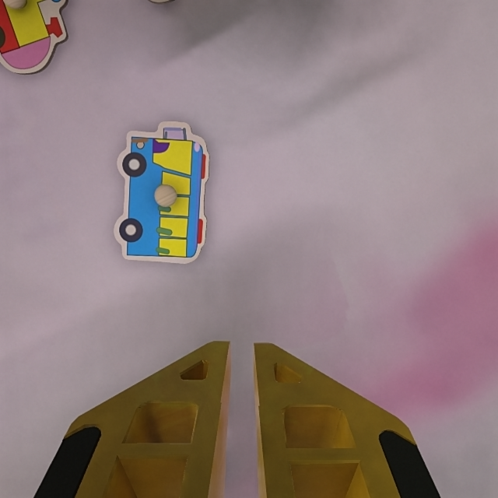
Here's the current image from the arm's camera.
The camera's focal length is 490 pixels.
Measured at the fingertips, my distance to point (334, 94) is 8.3 inches.
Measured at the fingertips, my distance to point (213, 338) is 7.6 inches.
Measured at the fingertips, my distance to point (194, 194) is 7.3 inches.
